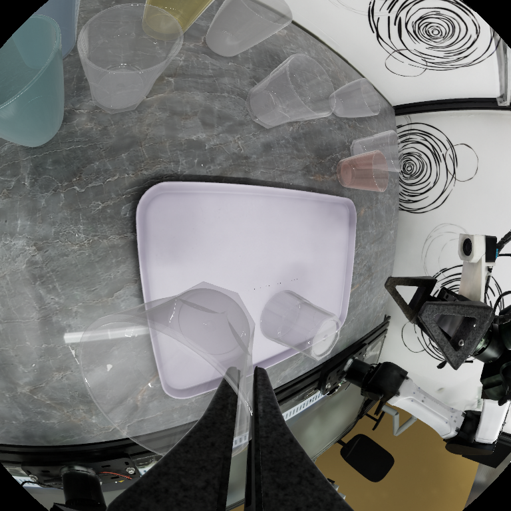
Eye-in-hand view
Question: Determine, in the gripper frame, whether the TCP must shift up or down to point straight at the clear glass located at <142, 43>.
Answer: up

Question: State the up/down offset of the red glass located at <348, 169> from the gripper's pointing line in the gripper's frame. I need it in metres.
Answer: up: 0.080 metres

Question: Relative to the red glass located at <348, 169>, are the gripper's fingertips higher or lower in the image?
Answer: lower

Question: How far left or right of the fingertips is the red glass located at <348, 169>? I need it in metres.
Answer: right: 0.154 metres

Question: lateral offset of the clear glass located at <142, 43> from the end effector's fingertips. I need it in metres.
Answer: left: 0.107 metres

